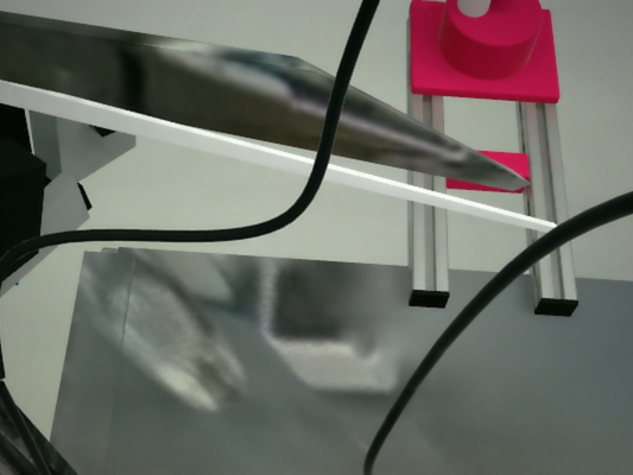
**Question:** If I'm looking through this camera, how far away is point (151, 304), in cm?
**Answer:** 74.0cm

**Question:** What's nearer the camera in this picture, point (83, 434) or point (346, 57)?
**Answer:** point (346, 57)

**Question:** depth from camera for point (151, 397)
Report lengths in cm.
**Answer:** 70.1cm

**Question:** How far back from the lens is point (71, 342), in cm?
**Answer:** 71.9cm

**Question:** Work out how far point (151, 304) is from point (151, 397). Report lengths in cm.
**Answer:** 7.9cm

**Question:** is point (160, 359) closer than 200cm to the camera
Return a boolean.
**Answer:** true

